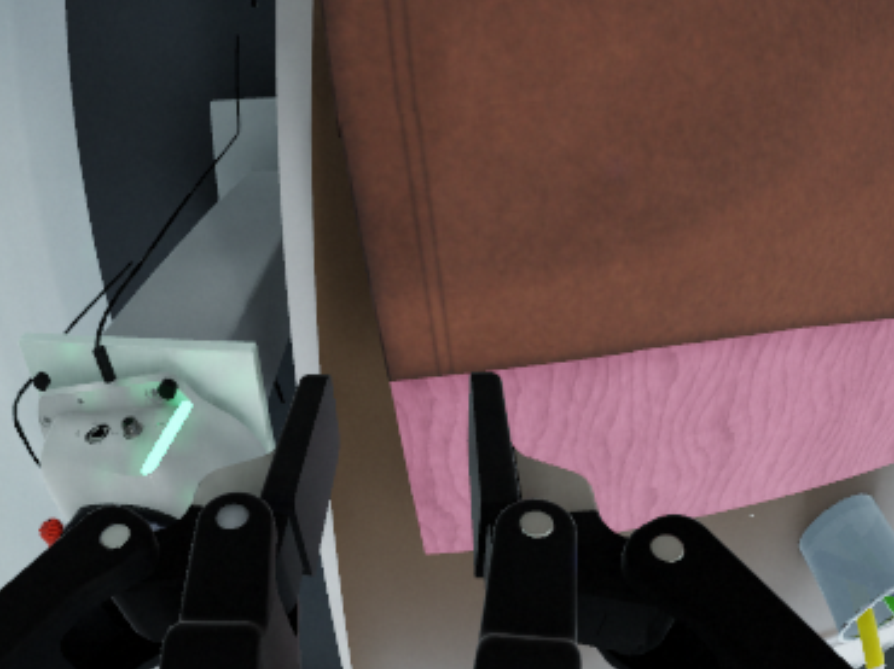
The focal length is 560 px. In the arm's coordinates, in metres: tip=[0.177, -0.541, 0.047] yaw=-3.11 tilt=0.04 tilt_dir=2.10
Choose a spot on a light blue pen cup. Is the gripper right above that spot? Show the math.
Light blue pen cup: pixel (846, 568)
Going straight down, the gripper lands at: (406, 322)
Offset right in the image ≈ 0.335 m
Offset up in the image ≈ -0.272 m
Image right, in the arm's axes = (cos(yaw), sin(yaw)) = (cos(-3.11), sin(-3.11)) = (-1.000, -0.032)
Image up, in the arm's axes = (-sin(yaw), cos(yaw)) = (0.032, -1.000)
Move = offset right × image right + offset up × image up = 0.335 × (-1.000, -0.032) + (-0.272) × (0.032, -1.000) = (-0.344, 0.261) m
Target = tip + move = (0.177, -0.541) + (-0.344, 0.261) = (-0.167, -0.280) m
Length of the move = √((-0.344)² + 0.261²) = 0.432 m
Lined up (within 0.02 m)? 0.432 ≥ 0.02, so no
